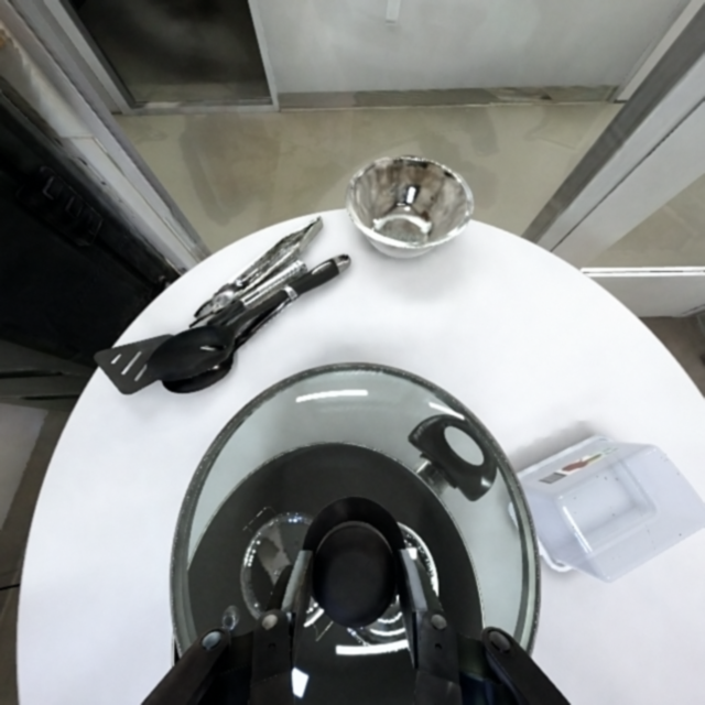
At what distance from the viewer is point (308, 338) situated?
0.396 m

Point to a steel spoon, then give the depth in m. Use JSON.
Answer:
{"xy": [225, 291], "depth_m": 0.407}

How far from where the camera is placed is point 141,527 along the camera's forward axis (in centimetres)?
31.0

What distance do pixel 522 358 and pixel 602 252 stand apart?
2.398ft

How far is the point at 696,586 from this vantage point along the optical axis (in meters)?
0.287

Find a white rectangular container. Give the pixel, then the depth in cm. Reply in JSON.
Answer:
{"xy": [549, 461], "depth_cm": 31.3}

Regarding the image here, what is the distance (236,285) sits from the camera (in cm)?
41.8

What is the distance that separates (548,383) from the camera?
36.9 cm

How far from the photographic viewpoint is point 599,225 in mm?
686

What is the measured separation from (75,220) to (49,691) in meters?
0.677

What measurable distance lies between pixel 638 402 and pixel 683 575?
0.653 feet

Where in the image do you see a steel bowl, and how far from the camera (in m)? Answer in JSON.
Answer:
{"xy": [436, 204], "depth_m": 0.451}

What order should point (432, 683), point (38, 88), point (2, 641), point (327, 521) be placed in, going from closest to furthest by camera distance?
point (432, 683), point (327, 521), point (38, 88), point (2, 641)

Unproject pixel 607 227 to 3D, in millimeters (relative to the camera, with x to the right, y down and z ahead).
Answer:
(701, -343, 693)

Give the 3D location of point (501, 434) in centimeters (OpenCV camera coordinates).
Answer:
(20.4, 11.2, 34.5)

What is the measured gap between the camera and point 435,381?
0.371 metres

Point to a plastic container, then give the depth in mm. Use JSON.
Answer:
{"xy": [595, 503], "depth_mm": 245}

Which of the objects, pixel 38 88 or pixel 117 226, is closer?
pixel 38 88

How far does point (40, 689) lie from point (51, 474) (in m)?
0.214

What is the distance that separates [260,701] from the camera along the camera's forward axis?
67 millimetres

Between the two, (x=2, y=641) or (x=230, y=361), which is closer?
(x=230, y=361)

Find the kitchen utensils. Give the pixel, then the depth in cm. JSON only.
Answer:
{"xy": [125, 382], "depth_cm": 32.8}
